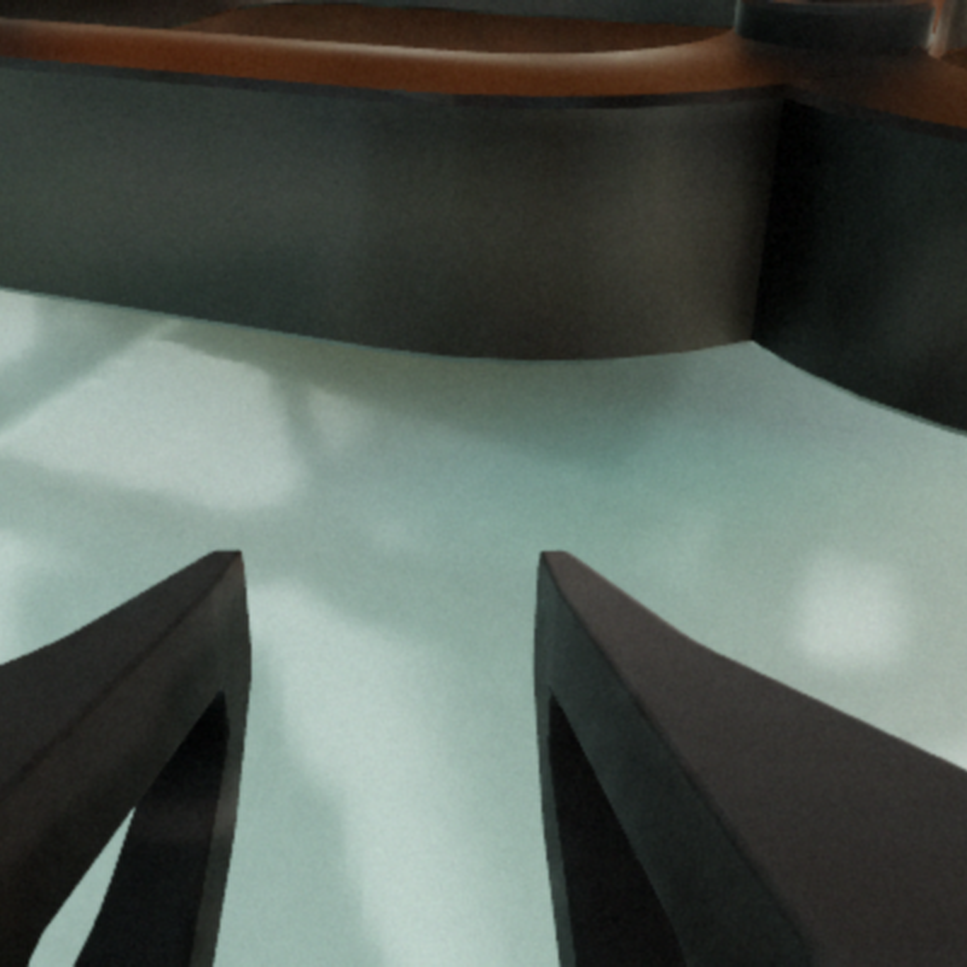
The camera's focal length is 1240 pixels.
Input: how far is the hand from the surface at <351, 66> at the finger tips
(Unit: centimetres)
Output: 5.0
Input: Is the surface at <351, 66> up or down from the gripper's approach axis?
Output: up
